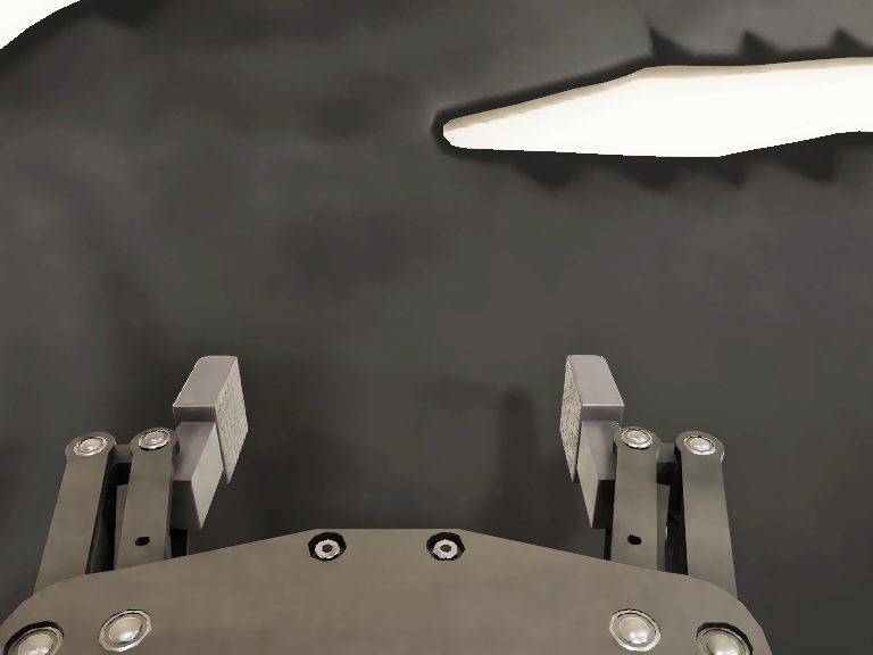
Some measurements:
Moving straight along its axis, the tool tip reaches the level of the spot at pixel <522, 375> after 43mm.
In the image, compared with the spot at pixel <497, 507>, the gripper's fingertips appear higher.
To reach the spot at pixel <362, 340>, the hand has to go left.
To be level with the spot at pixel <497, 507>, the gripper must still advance 23mm.
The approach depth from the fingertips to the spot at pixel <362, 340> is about 49mm.
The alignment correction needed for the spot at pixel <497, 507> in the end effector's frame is 22mm to the right and 50mm down.
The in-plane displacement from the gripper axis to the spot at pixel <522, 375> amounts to 29mm to the right and 23mm down.
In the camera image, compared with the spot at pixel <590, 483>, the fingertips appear higher.
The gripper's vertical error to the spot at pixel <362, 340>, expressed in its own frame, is 16mm down.
